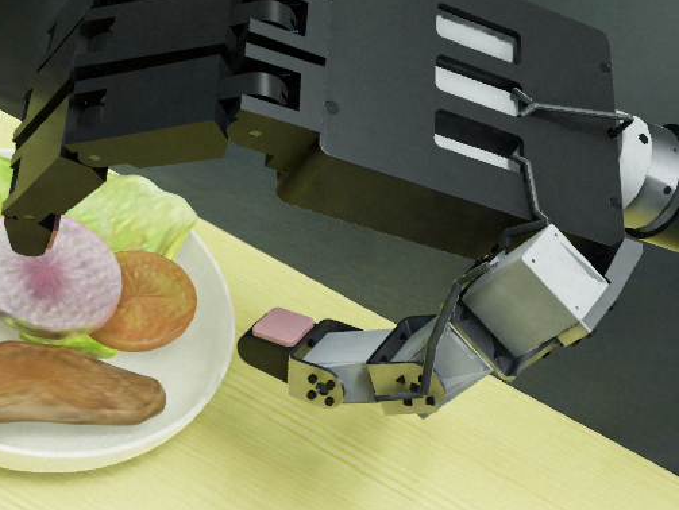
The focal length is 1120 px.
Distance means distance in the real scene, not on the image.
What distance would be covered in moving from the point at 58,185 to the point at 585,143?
20.6 centimetres

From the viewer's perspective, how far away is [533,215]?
41.2 cm

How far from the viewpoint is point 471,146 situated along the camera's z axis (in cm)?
44.2

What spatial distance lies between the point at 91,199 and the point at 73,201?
225mm

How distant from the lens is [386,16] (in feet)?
1.39

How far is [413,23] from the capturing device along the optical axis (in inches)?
16.86

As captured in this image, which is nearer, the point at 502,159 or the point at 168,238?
the point at 502,159

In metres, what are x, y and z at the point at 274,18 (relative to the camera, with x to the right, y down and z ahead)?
(-0.023, -0.085, 0.397)

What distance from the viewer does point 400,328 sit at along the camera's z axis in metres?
0.47

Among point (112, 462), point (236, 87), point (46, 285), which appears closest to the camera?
point (236, 87)

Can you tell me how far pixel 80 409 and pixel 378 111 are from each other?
232 millimetres

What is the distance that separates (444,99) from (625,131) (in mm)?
83

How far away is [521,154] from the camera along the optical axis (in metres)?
0.43

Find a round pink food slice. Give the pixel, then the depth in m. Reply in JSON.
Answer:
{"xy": [68, 281], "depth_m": 0.592}

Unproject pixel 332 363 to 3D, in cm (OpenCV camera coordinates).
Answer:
(-0.3, 4.4, 45.7)

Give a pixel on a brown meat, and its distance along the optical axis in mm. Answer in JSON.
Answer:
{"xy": [18, 371], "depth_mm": 537}

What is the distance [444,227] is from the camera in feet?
1.38

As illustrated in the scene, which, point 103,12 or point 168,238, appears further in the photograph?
point 168,238

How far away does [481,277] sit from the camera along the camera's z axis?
0.42 m
